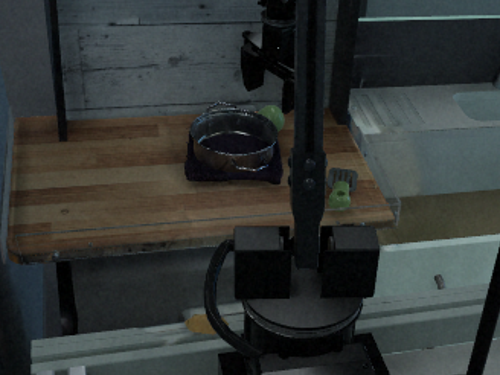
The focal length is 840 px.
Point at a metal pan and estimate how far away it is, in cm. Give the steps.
Position in the image: (259, 124)
Endpoints: (190, 126), (272, 153)
Size in the image = √((272 − 190)² + (153 − 126)²) = 86 px
True size ≈ 9.7 cm
Depth = focal length × true size ÷ size in the image = 840 × 9.7 ÷ 86 = 94.7 cm
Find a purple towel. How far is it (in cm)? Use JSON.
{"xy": [200, 173], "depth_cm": 90.6}
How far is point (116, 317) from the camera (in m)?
0.90
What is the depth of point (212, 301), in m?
0.64
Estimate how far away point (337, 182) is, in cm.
91.3
